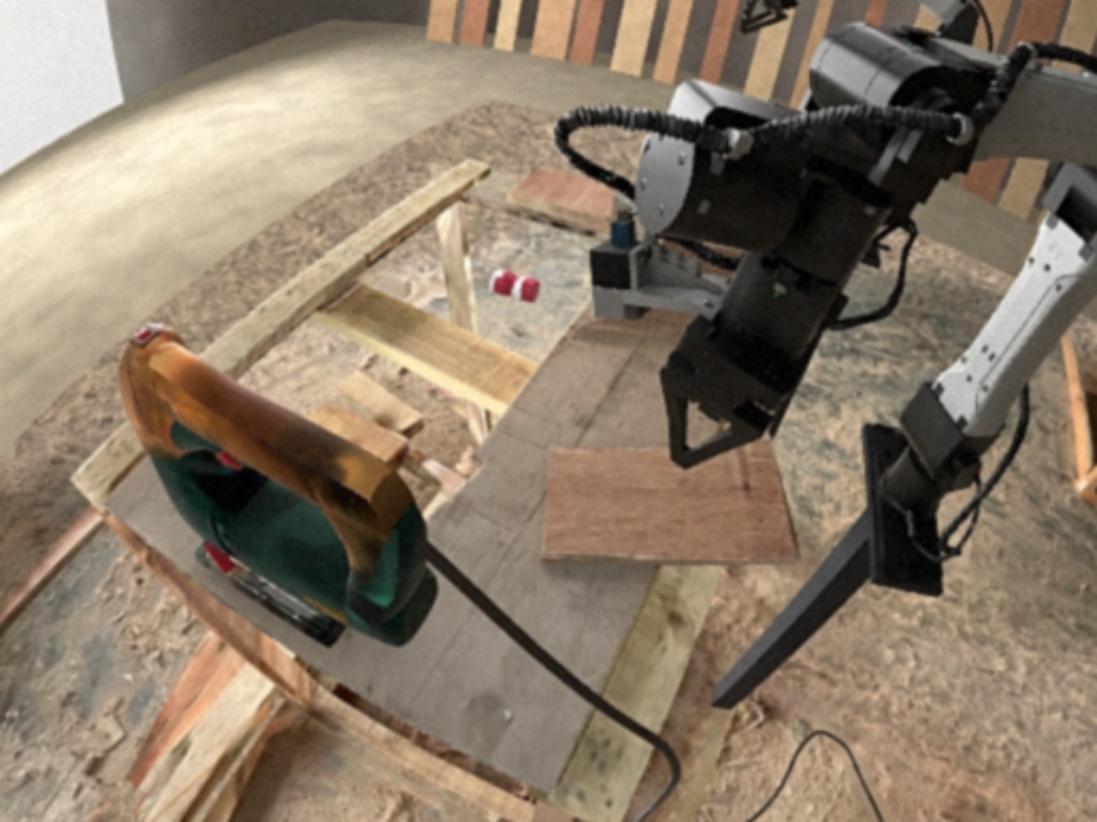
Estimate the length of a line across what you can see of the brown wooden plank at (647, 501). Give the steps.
True span ≈ 20.5 cm
Edge pixels: (545, 504), (785, 499)
Span in the image = sqrt((785 - 545)^2 + (504 - 499)^2) = 240 px
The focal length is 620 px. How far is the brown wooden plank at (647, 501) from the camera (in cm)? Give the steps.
Depth = focal length * true span / span in the image = 620 * 20.5 / 240 = 53.0 cm
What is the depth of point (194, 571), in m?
0.409
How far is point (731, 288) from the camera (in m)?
0.332
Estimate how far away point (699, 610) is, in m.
0.449
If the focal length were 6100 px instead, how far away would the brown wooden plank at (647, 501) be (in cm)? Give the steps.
Depth = focal length * true span / span in the image = 6100 * 20.5 / 240 = 521.0 cm
